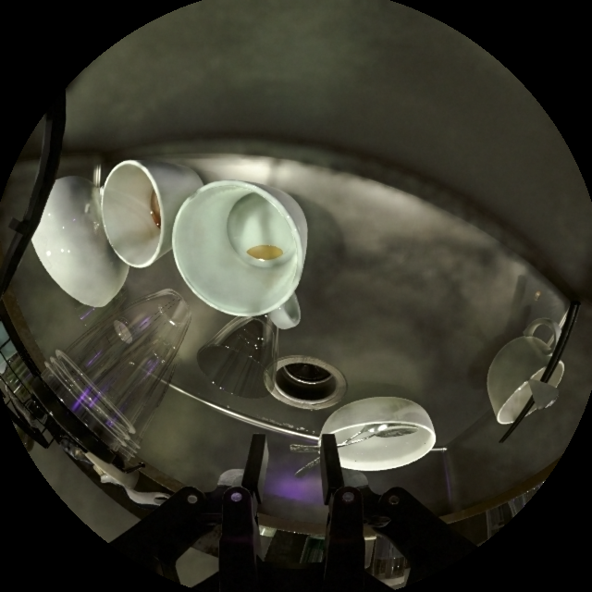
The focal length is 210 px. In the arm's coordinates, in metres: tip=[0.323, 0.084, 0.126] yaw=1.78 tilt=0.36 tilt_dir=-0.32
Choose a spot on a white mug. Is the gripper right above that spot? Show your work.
White mug: at (257, 267)
Going straight down, the gripper lands at: (319, 320)
Error right in the image: about -0.057 m
Error up in the image: about 0.059 m
Image right, in the arm's axes = (cos(yaw), sin(yaw)) = (cos(1.78), sin(1.78)) = (-0.208, 0.978)
Image up, in the arm's axes = (-sin(yaw), cos(yaw)) = (-0.978, -0.208)
Move = error right * image right + error up * image up = -0.057 * (-0.208, 0.978) + 0.059 * (-0.978, -0.208) = (-0.046, -0.068) m
Goal = tip + move = (0.323, 0.084) + (-0.046, -0.068) = (0.277, 0.016) m
Distance to move = sqrt((-0.046)^2 + (-0.068)^2) = 0.082 m
Lined up (within 0.02 m)? 0.082 >= 0.02, so no
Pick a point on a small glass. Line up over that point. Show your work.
Small glass: at (244, 369)
Going straight down, the gripper lands at: (319, 320)
Error right in the image: about -0.073 m
Error up in the image: about -0.047 m
Image right, in the arm's axes = (cos(yaw), sin(yaw)) = (cos(1.78), sin(1.78)) = (-0.208, 0.978)
Image up, in the arm's axes = (-sin(yaw), cos(yaw)) = (-0.978, -0.208)
Move = error right * image right + error up * image up = -0.073 * (-0.208, 0.978) + (-0.047) * (-0.978, -0.208) = (0.061, -0.062) m
Goal = tip + move = (0.323, 0.084) + (0.061, -0.062) = (0.384, 0.022) m
Distance to move = sqrt(0.061^2 + (-0.062)^2) = 0.087 m
Lined up before the move (within 0.02 m)? 0.087 >= 0.02, so no
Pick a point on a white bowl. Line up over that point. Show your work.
White bowl: at (384, 418)
Going straight down, the gripper lands at: (319, 320)
Error right in the image: about 0.085 m
Error up in the image: about -0.080 m
Image right, in the arm's axes = (cos(yaw), sin(yaw)) = (cos(1.78), sin(1.78)) = (-0.208, 0.978)
Image up, in the arm's axes = (-sin(yaw), cos(yaw)) = (-0.978, -0.208)
Move = error right * image right + error up * image up = 0.085 * (-0.208, 0.978) + (-0.080) * (-0.978, -0.208) = (0.061, 0.100) m
Goal = tip + move = (0.323, 0.084) + (0.061, 0.100) = (0.384, 0.184) m
Distance to move = sqrt(0.061^2 + 0.100^2) = 0.117 m
Lined up before the move (within 0.02 m)? 0.117 >= 0.02, so no
